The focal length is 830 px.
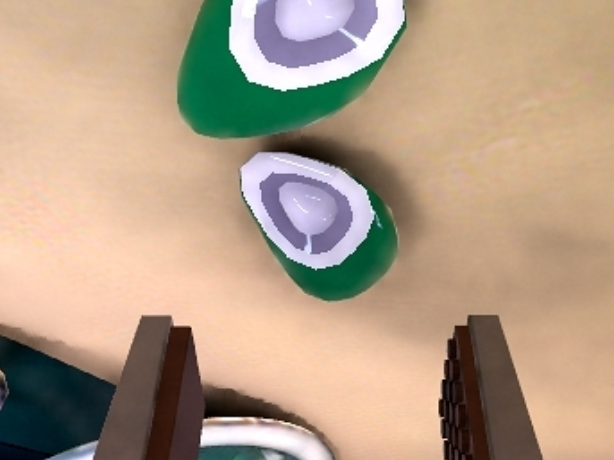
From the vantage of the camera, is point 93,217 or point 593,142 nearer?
point 593,142

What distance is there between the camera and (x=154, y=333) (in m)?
0.120

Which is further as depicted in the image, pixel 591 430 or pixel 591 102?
pixel 591 430

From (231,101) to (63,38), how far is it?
27mm

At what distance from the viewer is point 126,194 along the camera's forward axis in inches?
5.59

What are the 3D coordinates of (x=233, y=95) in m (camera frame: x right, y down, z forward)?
(-0.009, -0.017, 0.103)

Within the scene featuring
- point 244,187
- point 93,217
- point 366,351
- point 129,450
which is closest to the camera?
point 129,450

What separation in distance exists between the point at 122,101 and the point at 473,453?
7.0 centimetres

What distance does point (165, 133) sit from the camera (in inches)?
5.03

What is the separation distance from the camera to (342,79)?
0.331ft

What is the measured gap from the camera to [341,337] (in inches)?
7.15

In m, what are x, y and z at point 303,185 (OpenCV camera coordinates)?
(-0.001, -0.007, 0.126)

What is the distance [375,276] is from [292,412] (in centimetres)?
9.1

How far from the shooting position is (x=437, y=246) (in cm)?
14.9

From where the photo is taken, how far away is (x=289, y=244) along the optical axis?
5.25 inches

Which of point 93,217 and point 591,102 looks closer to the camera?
point 591,102

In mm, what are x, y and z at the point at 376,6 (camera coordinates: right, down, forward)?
(8, -25, 94)

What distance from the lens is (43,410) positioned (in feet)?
0.797

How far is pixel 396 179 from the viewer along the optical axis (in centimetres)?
13.3

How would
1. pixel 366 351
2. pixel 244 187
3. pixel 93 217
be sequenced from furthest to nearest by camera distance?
pixel 366 351, pixel 93 217, pixel 244 187

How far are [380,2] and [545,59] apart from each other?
0.028 meters

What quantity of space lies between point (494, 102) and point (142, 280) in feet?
0.269

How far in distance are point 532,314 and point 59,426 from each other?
0.509 ft
